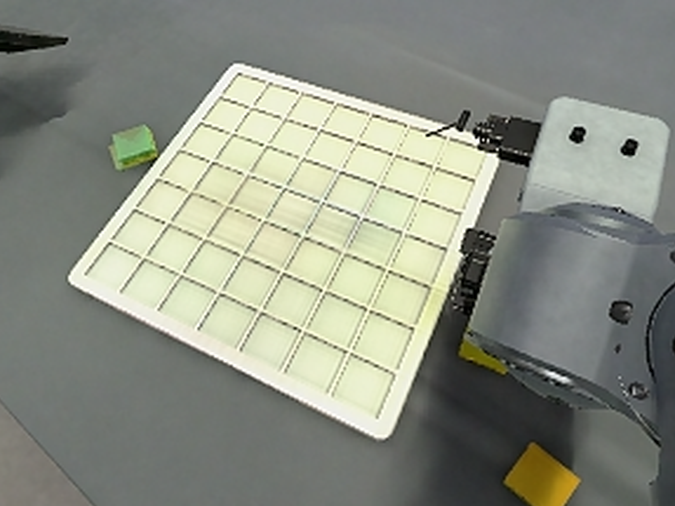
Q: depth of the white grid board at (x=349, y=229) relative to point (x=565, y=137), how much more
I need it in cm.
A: My estimate is 14.2 centimetres.
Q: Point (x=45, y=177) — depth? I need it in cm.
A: Estimated at 43.9 centimetres.
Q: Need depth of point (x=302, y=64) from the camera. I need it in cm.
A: I'd estimate 50.0 centimetres.
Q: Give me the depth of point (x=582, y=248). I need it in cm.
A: 17.4 centimetres or so.
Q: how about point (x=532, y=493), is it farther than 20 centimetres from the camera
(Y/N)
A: Y.
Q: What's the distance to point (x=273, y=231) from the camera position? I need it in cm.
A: I'd say 41.4 centimetres.
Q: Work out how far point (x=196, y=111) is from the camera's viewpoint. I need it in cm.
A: About 46.6 centimetres from the camera.
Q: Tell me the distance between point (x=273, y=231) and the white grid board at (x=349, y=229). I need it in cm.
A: Somewhere around 5.1 centimetres.
